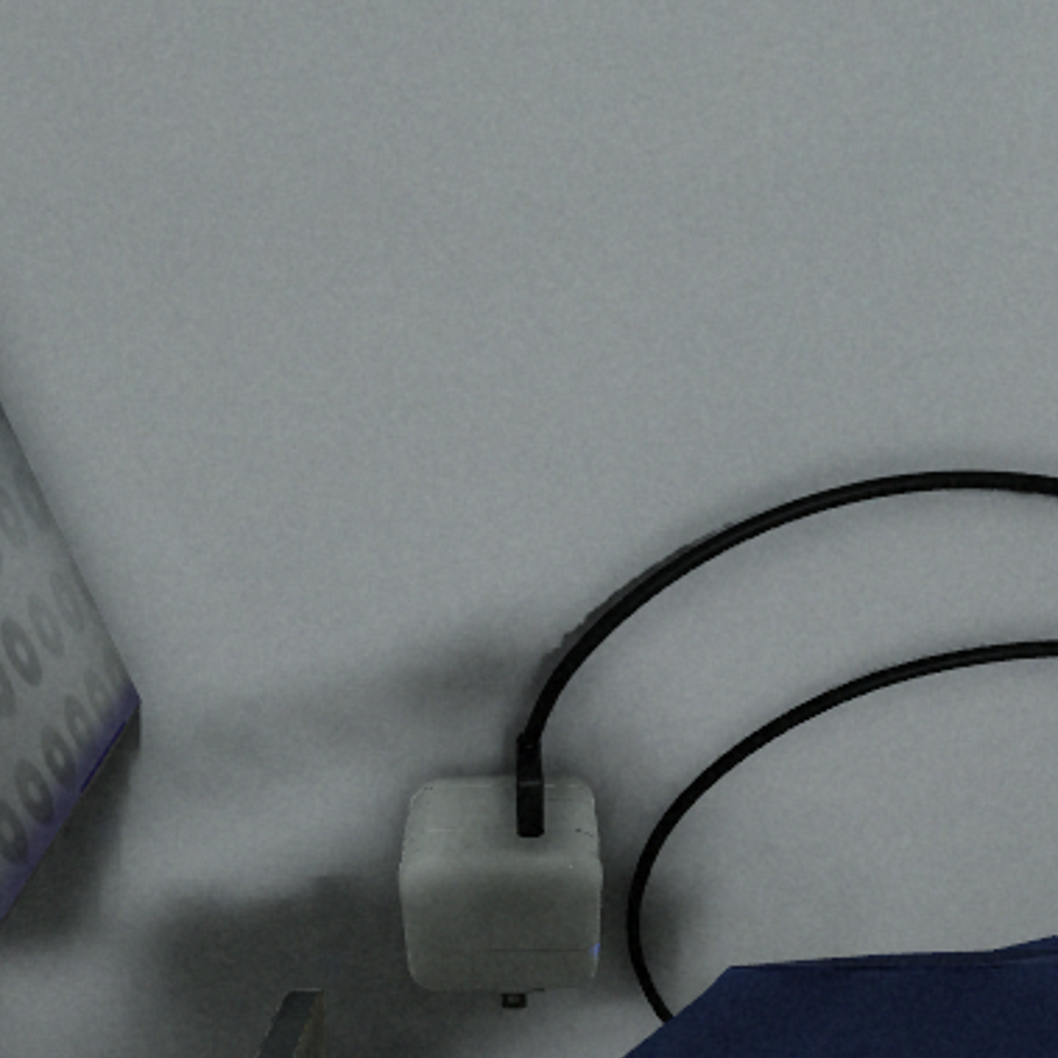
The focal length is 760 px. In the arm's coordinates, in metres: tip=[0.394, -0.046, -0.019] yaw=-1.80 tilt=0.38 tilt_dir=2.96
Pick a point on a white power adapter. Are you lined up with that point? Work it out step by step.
White power adapter: pixel (515, 911)
Where the gripper would land: (522, 896)
Error right in the image ~ -0.001 m
Error up in the image ~ -0.004 m
Image right, in the arm's axes = (cos(yaw), sin(yaw)) = (cos(-1.80), sin(-1.80)) = (-0.227, -0.974)
Image up, in the arm's axes = (-sin(yaw), cos(yaw)) = (0.974, -0.227)
Move = error right * image right + error up * image up = -0.001 * (-0.227, -0.974) + (-0.004) * (0.974, -0.227) = (-0.004, 0.002) m
New position = tip + move = (0.394, -0.046) + (-0.004, 0.002) = (0.390, -0.044) m
Length of the move = sqrt((-0.004)**2 + 0.002**2) = 0.004 m
Lined up (within 0.02 m)? 0.004 < 0.02, so yes
